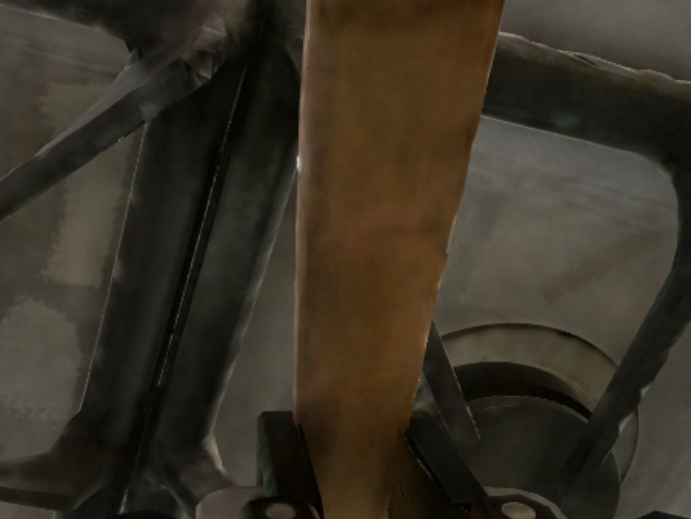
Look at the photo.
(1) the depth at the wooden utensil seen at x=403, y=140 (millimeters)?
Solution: 136
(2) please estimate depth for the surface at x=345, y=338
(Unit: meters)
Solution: 0.151
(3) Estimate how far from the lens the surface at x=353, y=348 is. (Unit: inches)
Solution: 6.0
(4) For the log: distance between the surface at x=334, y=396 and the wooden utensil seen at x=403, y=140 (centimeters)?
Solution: 4.8
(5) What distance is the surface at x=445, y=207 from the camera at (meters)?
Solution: 0.142
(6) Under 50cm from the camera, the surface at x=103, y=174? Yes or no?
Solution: Yes
